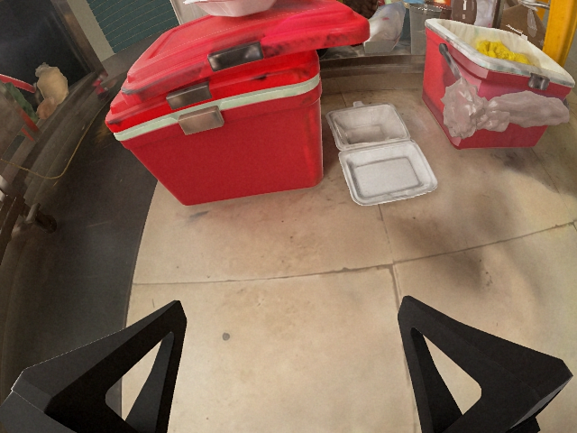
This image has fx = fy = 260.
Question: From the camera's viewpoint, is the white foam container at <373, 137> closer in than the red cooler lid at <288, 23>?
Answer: Nope

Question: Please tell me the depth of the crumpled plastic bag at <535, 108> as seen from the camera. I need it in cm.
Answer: Roughly 29.1 cm

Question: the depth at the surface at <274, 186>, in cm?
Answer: Roughly 47.1 cm

